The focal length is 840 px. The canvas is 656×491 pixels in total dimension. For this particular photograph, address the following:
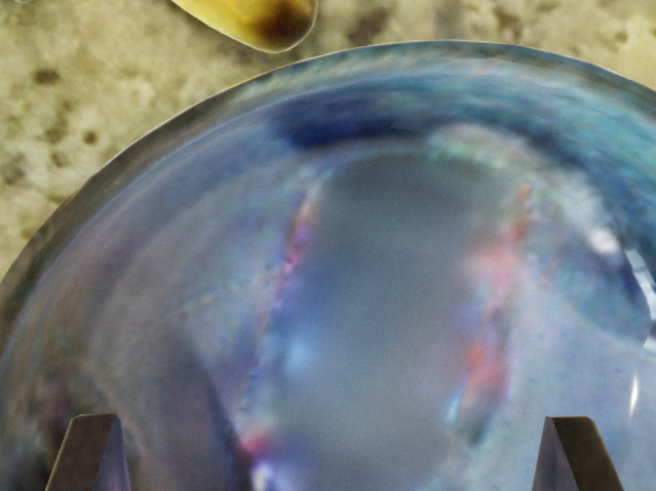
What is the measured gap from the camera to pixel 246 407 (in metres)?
0.222

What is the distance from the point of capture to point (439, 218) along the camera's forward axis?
22.0 centimetres

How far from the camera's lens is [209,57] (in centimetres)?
21.1

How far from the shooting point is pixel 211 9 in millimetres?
187

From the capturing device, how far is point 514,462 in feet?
0.787

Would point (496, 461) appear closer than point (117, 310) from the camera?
No

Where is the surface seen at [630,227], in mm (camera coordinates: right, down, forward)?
(76, -5, 214)

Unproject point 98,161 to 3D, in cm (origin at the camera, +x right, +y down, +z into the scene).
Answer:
(-5.8, -2.1, 21.1)

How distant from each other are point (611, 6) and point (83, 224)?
15.2 cm

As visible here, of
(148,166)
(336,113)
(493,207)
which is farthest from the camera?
(493,207)

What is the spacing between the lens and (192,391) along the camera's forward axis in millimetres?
218

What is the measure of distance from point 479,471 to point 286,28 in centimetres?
13.3

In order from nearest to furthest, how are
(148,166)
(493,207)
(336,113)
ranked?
(148,166) → (336,113) → (493,207)

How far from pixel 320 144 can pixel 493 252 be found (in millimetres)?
56

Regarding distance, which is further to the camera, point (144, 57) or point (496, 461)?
point (496, 461)

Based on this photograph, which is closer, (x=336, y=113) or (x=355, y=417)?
(x=336, y=113)

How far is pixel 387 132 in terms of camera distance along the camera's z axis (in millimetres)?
206

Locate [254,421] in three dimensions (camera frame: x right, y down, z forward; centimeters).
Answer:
(-2.0, 4.7, 22.3)

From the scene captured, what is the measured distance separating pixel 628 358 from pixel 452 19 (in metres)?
0.103

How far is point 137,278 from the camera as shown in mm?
205

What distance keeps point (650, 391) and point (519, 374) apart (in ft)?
0.114

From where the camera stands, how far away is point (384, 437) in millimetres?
230
